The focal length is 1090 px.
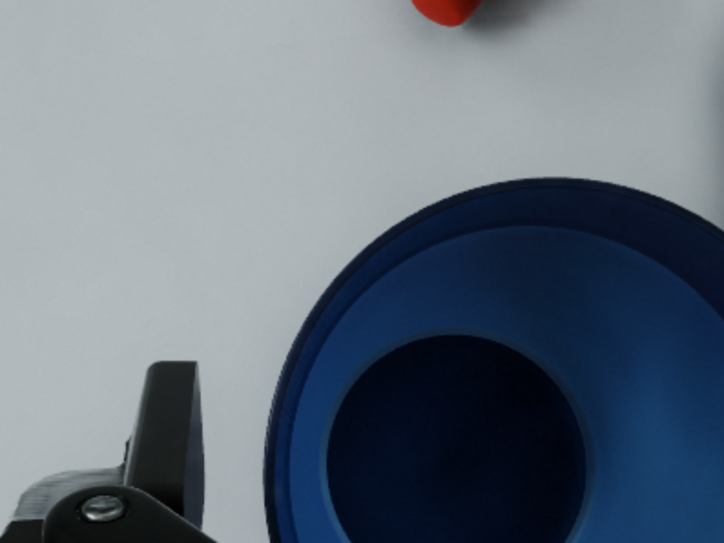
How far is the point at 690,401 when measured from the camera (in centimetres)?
17.7

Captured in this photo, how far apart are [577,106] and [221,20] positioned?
7.8cm

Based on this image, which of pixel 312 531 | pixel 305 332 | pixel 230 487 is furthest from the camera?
pixel 230 487

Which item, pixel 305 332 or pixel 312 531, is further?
pixel 312 531

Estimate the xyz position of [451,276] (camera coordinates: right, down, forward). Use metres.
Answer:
(0.015, 0.001, 0.179)

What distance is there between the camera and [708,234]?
14.4 cm

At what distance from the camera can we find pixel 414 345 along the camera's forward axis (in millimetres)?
220

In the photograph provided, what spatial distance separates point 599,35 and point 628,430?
0.088m

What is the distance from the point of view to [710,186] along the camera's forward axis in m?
0.235

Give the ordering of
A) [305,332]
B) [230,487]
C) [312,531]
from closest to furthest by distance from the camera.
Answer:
[305,332], [312,531], [230,487]

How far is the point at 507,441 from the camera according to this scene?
21.9 centimetres

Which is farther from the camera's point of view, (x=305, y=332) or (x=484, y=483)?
(x=484, y=483)

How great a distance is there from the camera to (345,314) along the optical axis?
15.4 cm

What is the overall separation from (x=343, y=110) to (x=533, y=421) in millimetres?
75

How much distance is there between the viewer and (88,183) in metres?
0.224

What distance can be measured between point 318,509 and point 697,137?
0.376ft

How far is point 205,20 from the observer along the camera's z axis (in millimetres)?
232

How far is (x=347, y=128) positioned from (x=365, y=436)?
65 millimetres

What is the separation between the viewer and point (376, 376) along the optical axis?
21.9 cm

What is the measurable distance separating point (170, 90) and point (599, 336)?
10.2 centimetres

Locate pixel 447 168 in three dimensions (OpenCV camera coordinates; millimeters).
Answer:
(18, -22, 231)

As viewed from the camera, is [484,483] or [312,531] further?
[484,483]

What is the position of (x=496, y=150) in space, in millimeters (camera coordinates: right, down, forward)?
(28, -26, 233)
